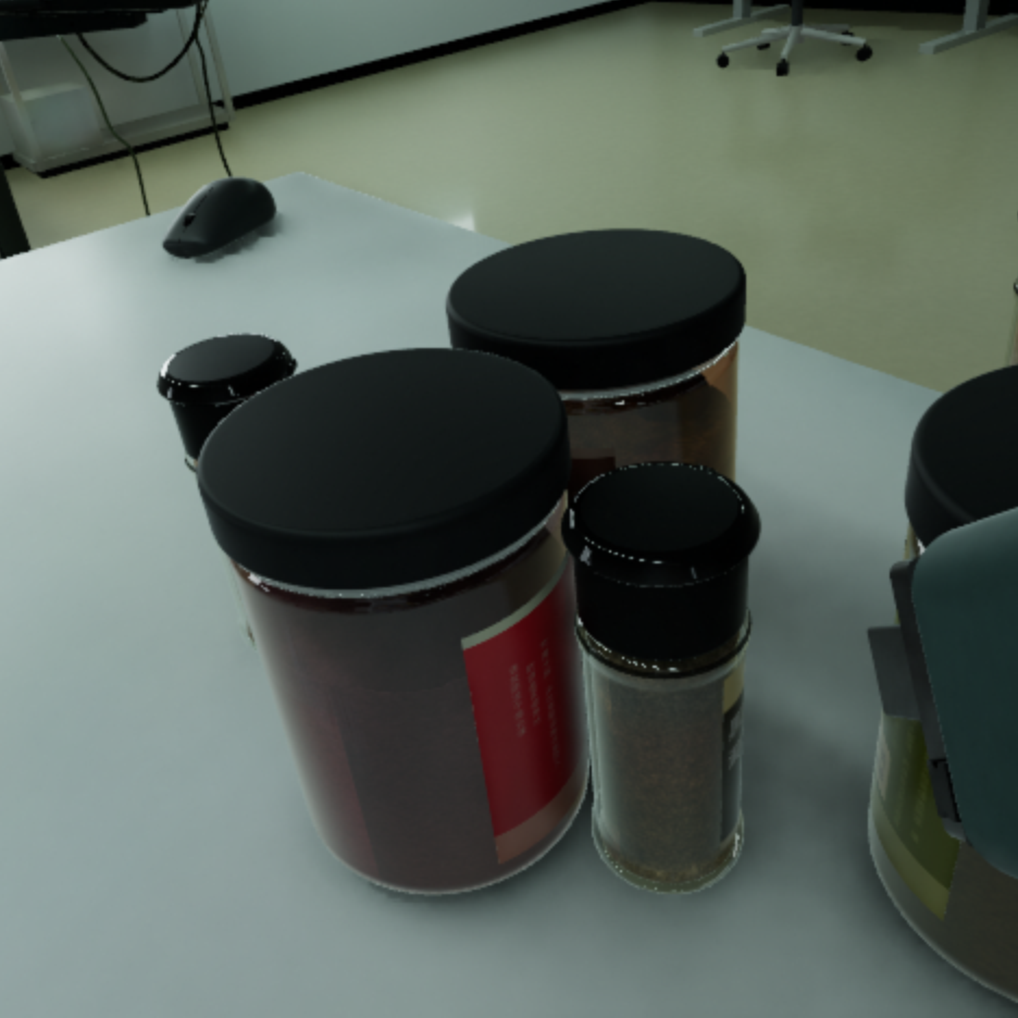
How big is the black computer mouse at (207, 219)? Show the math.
Real size ≈ 9.2 cm
Endpoints: (163, 244), (267, 187)
Size in the image = √((267 − 163)² + (244 − 187)²) = 119 px
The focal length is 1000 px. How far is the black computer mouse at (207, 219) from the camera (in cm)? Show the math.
Depth = focal length × real size ÷ size in the image = 1000 × 9.2 ÷ 119 = 77.3 cm
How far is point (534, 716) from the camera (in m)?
0.238
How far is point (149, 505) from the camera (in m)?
0.453
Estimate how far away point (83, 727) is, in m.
0.337
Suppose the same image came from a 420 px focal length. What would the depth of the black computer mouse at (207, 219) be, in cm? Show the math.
Depth = focal length × real size ÷ size in the image = 420 × 9.2 ÷ 119 = 32.5 cm
